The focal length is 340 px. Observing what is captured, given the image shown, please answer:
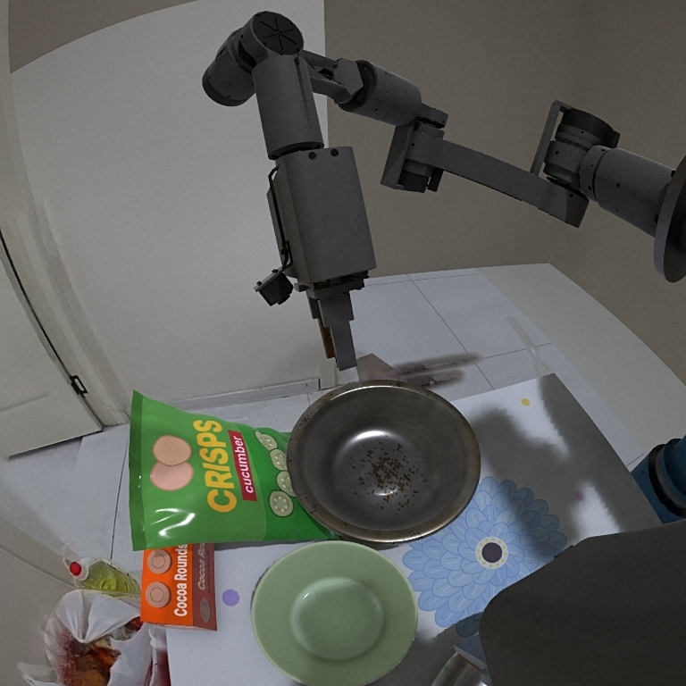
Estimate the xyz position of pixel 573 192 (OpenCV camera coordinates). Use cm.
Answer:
(33.5, -21.9, 37.8)

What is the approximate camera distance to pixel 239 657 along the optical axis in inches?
7.43

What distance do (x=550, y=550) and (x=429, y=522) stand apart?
5.95 inches

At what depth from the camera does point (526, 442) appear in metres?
0.358

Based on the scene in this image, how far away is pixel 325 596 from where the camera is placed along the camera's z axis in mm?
235

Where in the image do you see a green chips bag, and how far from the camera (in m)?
(195, 466), 0.221 m

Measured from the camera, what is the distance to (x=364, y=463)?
34.9cm

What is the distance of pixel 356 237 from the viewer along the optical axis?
20.5cm

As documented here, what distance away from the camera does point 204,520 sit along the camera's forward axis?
19.8 centimetres

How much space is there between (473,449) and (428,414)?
2.82 inches

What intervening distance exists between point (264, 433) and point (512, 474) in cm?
27.3

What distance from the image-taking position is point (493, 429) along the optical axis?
1.241 feet

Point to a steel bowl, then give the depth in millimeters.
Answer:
[395,435], 375 millimeters

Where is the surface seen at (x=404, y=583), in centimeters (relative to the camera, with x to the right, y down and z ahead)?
(4.5, 17.7, 20.3)

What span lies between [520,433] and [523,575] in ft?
0.586

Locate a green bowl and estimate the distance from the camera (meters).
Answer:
(307,601), 0.231 meters

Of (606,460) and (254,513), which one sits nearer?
(254,513)

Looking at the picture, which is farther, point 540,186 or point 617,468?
point 540,186

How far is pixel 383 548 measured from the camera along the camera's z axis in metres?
0.276

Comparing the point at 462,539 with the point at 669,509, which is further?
the point at 669,509
